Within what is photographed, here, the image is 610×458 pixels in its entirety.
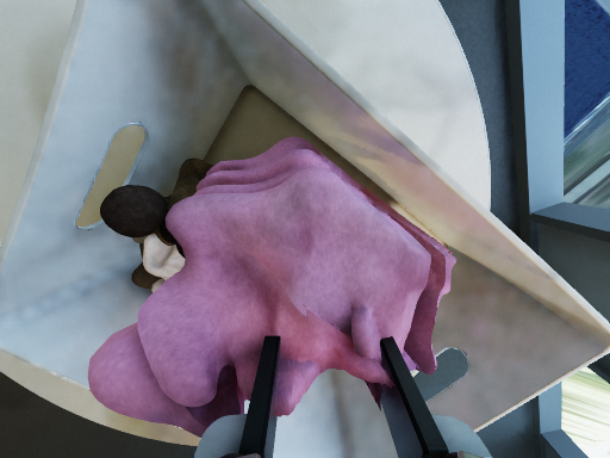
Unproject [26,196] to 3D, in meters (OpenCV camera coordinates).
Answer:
(-0.160, -0.019, 0.117)

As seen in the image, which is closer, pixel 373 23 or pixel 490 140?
pixel 373 23

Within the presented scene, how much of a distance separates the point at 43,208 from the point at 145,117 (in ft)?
0.284

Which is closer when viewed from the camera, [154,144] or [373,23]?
[154,144]

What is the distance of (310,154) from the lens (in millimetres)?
113

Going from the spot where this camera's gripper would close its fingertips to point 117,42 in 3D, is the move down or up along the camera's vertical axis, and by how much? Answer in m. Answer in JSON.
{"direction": "up", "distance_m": 0.153}

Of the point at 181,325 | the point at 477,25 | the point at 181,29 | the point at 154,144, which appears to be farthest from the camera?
the point at 477,25

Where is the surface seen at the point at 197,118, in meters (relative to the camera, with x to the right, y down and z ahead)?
(-0.104, -0.106, 0.196)

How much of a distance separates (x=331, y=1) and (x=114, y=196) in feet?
0.893

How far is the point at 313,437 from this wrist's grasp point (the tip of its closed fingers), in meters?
0.244

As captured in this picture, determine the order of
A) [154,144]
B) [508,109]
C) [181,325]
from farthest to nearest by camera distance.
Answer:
1. [508,109]
2. [154,144]
3. [181,325]

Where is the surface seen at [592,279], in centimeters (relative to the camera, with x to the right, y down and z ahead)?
(163.8, 28.8, 115.8)

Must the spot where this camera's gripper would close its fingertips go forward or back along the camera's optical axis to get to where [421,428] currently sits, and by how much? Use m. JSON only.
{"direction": "back", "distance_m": 0.036}

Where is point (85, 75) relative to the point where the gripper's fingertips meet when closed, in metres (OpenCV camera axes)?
(-0.123, -0.133, 0.011)

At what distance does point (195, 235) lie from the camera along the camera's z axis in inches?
3.65

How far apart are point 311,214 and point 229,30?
139 mm

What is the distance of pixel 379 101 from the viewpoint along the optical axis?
238 millimetres

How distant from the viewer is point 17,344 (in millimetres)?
159

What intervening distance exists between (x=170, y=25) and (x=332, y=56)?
16.5 cm

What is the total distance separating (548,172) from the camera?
124.0cm

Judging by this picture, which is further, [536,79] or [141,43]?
[536,79]

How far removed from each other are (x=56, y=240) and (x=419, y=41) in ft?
1.249

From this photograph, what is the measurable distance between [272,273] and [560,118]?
6.257 ft

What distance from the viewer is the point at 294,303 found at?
0.283 ft

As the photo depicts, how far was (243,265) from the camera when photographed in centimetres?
9.8

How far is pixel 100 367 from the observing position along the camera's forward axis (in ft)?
0.261

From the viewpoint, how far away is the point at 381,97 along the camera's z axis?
23.6 cm
